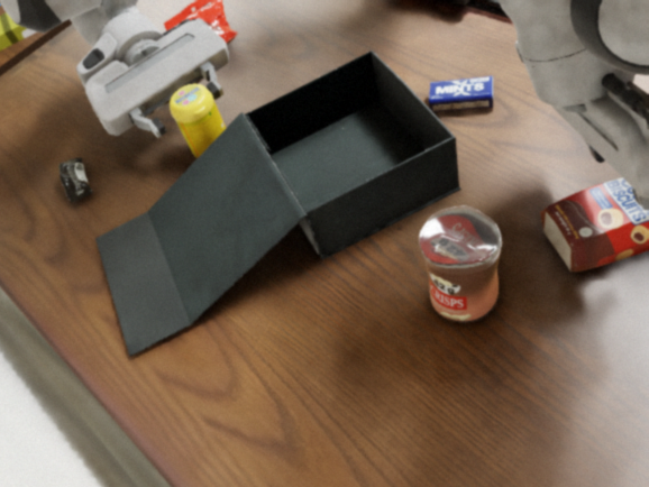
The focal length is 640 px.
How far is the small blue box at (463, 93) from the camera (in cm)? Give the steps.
Physical span: about 7.7 cm
Opposite edges: (428, 96), (492, 92)
Apparent span = sqrt((492 - 428)^2 + (96 - 92)^2) = 64 px
Depth = focal length * physical span / apparent span = 640 * 7.7 / 64 = 77.0 cm
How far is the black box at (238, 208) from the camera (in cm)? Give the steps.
Physical span: about 44.0 cm
Opposite edges: (105, 275), (432, 111)
Apparent span = sqrt((432 - 105)^2 + (275 - 111)^2) = 366 px
Depth = focal length * physical span / apparent span = 640 * 44.0 / 366 = 76.9 cm
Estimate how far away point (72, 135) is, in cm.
100.3
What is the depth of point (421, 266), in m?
0.70
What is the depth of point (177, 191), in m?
0.82
